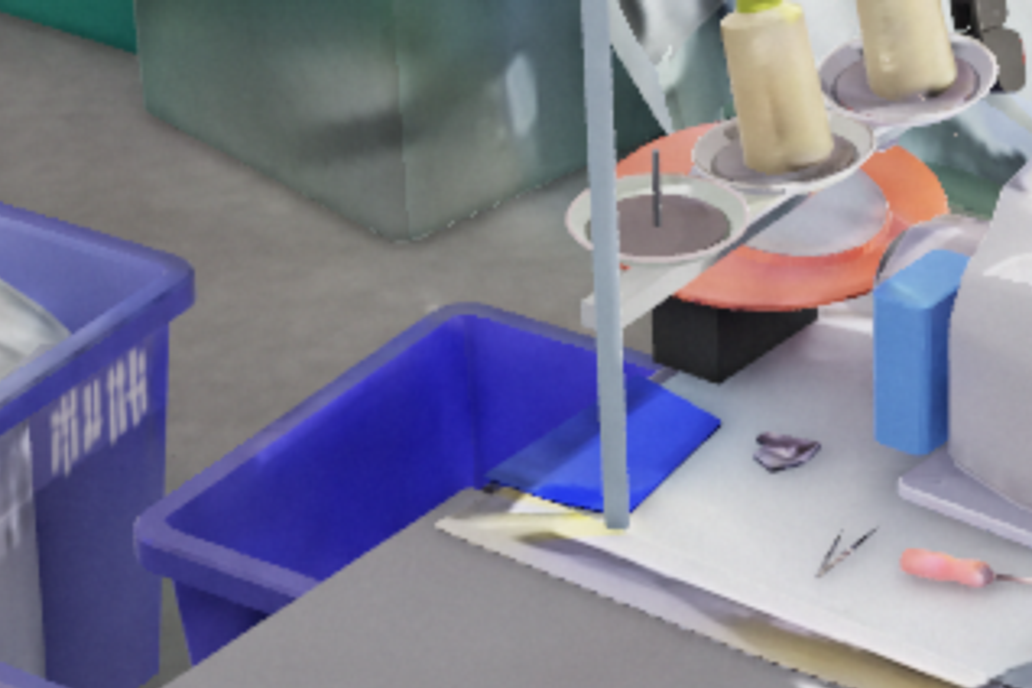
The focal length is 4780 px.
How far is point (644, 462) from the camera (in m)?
3.446
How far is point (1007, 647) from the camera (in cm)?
321.7
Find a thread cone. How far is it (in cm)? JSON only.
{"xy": [793, 102], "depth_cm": 338.8}
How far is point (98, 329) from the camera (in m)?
4.330
